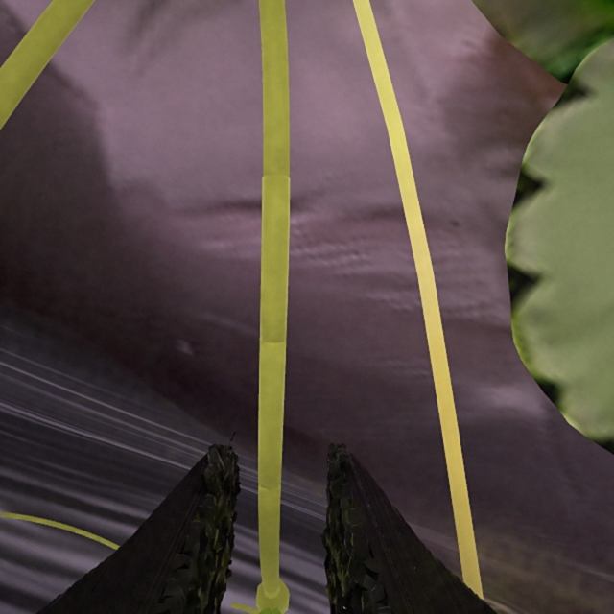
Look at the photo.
**Question:** Check: the spot at (45, 12) lies to the left of the end effector?
**Answer:** yes

**Question:** What's the depth of the spot at (45, 12) in this frame? A rough figure will do.
**Answer:** 7 centimeters

**Question:** Check whether the spot at (284, 29) sits less than 10 centimeters away from the jaw tips.
**Answer:** yes

